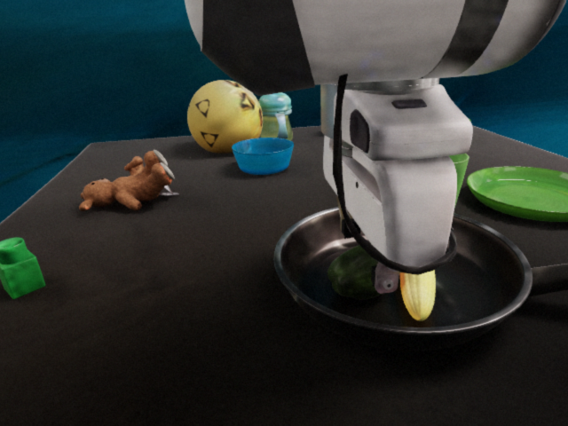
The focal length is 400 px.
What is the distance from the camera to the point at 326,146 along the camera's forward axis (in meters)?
0.408

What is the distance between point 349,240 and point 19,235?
0.441m

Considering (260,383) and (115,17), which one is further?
(115,17)

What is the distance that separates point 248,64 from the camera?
0.169m

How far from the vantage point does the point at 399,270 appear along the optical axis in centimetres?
22.1

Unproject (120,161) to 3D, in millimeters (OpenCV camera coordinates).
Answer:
(-346, -110, 866)

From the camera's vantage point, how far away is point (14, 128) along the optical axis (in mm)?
991

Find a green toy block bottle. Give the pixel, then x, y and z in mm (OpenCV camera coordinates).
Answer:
(16, 271), at (-268, 58, 413)

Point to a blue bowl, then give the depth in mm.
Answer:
(262, 152), 813 mm

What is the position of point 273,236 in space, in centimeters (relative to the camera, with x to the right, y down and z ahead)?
(-1.3, 3.0, 51.7)

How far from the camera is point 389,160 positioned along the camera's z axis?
0.241 m

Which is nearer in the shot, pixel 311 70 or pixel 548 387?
pixel 311 70

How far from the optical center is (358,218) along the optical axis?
31.9 centimetres

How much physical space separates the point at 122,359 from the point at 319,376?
16.2cm

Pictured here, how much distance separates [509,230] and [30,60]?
1.005 metres

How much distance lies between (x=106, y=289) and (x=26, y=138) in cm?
78.1

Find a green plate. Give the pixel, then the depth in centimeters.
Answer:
[506, 187], 62.3 centimeters

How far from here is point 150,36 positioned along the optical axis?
91.9 cm

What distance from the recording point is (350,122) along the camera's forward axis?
0.876ft

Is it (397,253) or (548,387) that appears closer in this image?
(397,253)

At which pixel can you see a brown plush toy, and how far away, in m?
(138, 191), 0.621 m
